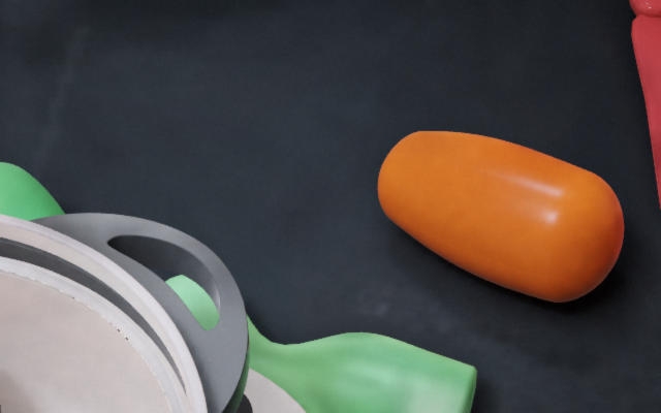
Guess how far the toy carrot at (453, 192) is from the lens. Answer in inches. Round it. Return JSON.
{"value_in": 17}
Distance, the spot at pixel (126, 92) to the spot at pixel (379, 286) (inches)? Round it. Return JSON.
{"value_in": 4}
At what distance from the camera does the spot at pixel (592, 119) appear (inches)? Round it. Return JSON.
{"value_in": 19}
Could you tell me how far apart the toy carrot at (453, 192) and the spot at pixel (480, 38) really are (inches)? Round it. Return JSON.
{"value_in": 4}
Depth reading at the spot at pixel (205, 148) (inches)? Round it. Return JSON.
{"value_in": 19}
